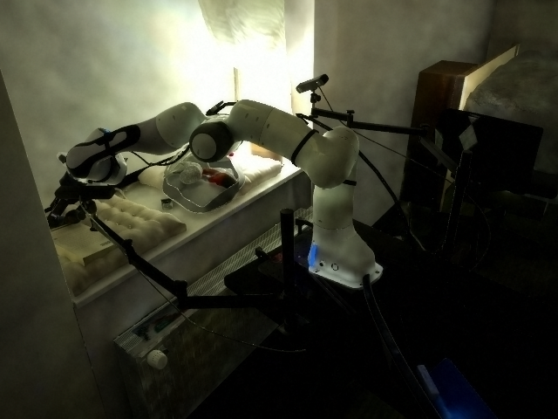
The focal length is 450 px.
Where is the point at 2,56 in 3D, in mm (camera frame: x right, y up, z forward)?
(-825, 456, 1333)

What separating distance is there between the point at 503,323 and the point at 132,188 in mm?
1439

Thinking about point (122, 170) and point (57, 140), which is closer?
point (122, 170)

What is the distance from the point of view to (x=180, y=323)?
1.456 metres

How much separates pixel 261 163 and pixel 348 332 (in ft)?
3.254

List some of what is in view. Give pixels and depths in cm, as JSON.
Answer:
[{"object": "multicoloured clothing", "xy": [218, 178], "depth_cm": 170.0}, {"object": "white cushion", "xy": [251, 169], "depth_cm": 184.5}]

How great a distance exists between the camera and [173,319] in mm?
1470

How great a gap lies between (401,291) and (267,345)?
102.6cm

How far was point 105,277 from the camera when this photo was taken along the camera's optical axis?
1.343 m

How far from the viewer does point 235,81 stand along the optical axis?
7.192ft

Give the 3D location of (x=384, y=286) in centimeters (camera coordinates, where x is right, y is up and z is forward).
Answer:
(29.8, -21.7, 125.6)

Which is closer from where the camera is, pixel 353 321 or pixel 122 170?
pixel 353 321

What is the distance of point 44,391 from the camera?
1254mm

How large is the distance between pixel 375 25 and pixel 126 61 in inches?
50.10

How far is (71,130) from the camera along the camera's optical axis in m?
1.576

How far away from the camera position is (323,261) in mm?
1255

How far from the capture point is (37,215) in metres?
1.094

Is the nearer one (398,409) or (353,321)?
(398,409)
